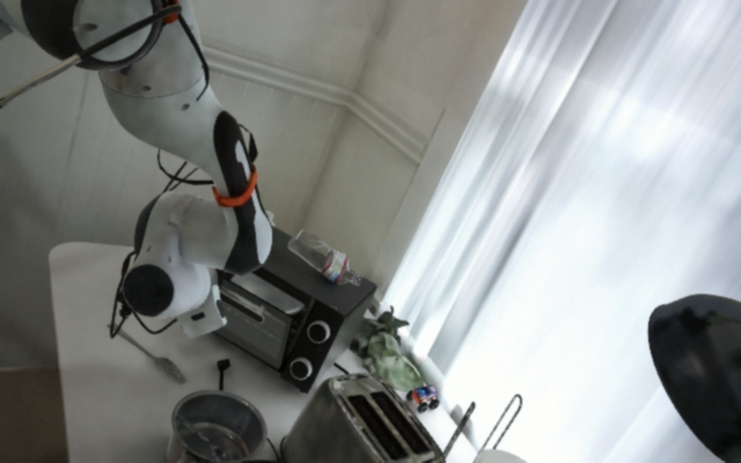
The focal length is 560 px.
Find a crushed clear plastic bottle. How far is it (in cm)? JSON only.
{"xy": [329, 267], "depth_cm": 119.4}
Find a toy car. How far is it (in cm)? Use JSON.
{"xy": [425, 392], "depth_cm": 126.9}
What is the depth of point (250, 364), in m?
1.186
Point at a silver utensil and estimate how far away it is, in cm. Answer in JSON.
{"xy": [162, 364], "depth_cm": 106.5}
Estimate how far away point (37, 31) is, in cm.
42.7
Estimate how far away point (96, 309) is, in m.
1.144
